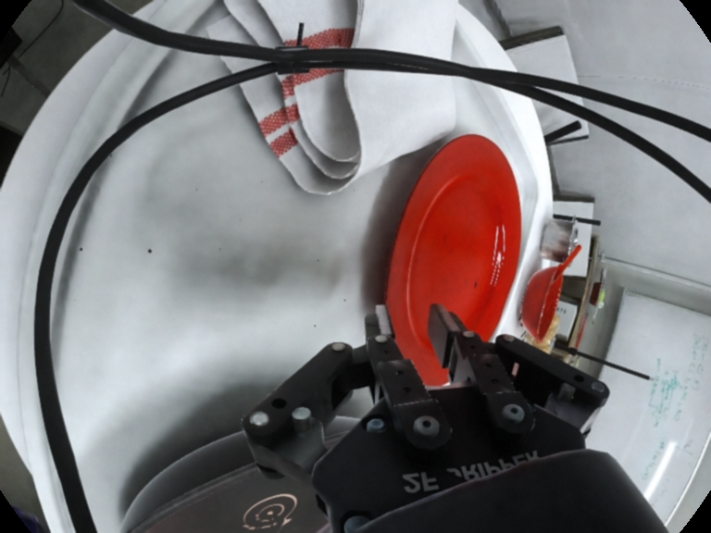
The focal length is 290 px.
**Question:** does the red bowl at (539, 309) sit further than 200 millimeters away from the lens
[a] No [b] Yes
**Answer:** [b] Yes

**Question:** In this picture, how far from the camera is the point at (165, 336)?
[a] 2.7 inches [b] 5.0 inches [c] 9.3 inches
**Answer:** [b] 5.0 inches

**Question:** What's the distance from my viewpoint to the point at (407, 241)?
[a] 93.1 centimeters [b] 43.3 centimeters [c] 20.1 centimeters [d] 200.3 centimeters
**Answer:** [c] 20.1 centimeters

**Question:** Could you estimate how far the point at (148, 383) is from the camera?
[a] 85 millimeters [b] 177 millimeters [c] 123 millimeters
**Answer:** [c] 123 millimeters

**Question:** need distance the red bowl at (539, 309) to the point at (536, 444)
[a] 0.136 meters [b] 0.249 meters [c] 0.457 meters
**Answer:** [c] 0.457 meters

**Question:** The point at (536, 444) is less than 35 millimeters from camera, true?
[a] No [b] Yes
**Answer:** [a] No

